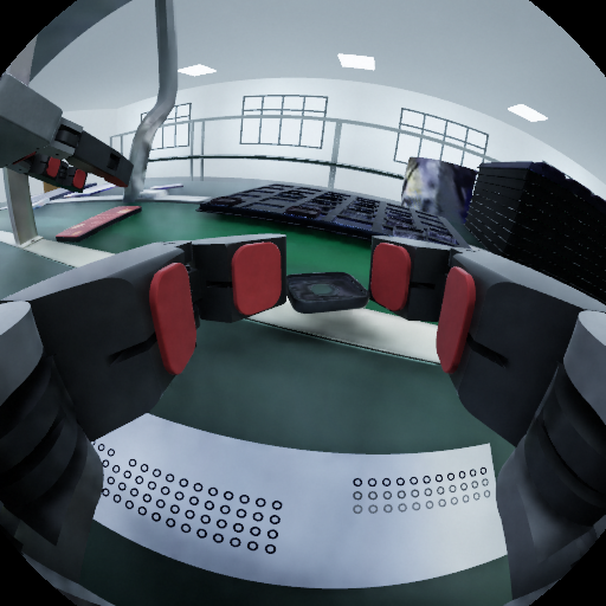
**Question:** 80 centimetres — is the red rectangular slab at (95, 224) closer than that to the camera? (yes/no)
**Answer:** Yes.

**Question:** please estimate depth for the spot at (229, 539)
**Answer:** 6 centimetres.

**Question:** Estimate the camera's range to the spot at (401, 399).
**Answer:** 13 centimetres.

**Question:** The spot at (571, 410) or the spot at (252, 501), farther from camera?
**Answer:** The spot at (252, 501).

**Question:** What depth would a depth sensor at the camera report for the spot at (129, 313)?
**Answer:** 6 centimetres.

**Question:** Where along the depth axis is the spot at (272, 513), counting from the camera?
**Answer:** 8 centimetres.

